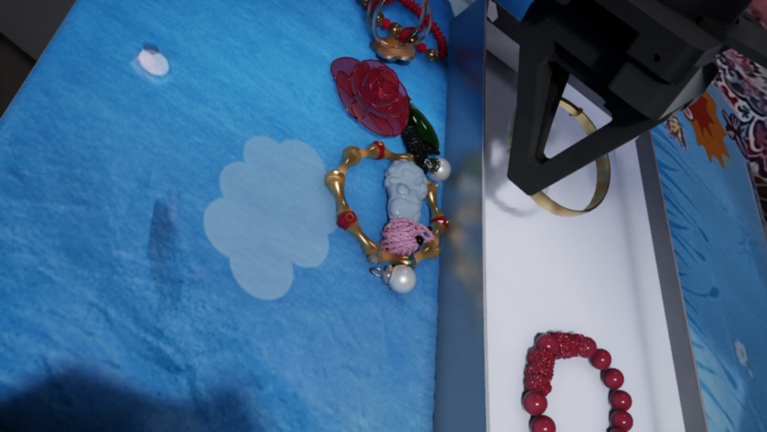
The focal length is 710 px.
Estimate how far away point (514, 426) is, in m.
0.34
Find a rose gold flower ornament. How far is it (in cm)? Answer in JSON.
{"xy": [392, 52], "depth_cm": 40.1}
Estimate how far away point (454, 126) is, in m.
0.41
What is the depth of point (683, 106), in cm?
27.8
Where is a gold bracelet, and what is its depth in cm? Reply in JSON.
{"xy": [349, 158], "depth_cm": 34.4}
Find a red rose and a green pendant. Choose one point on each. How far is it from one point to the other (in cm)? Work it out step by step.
Red rose: at (364, 90), depth ≈ 36.5 cm
Green pendant: at (416, 133), depth ≈ 38.4 cm
Offset in the image plane ≈ 3.4 cm
Depth offset = 38.4 - 36.5 = 1.9 cm
Distance = sqrt(offset in the image plane^2 + depth offset^2) = sqrt(3.4^2 + 1.9^2) = 3.9 cm
